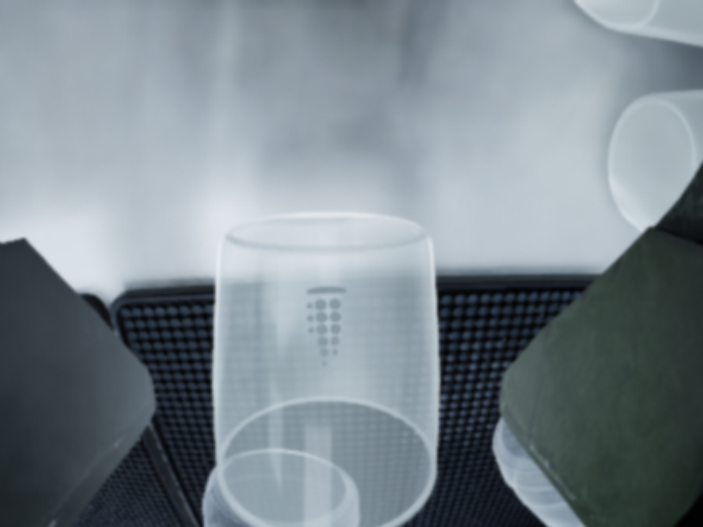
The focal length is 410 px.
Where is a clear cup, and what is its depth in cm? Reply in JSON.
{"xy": [371, 333], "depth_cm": 10.4}
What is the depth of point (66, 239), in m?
0.171
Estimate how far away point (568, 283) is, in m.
0.171
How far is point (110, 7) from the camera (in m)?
0.121
